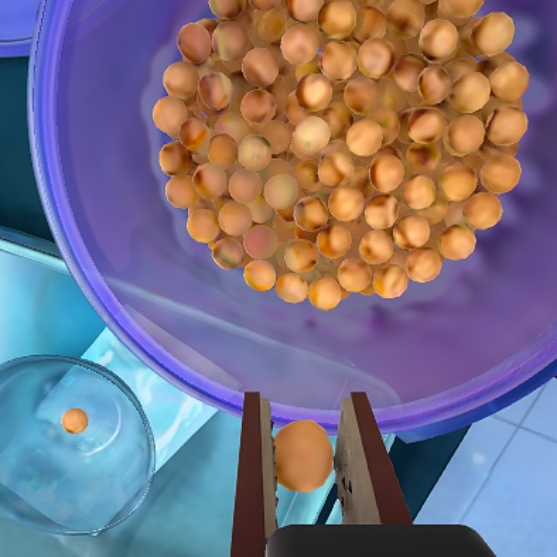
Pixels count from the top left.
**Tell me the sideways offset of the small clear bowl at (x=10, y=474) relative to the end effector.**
Left by 16.7 cm

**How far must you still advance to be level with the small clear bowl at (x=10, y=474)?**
About 17.4 cm

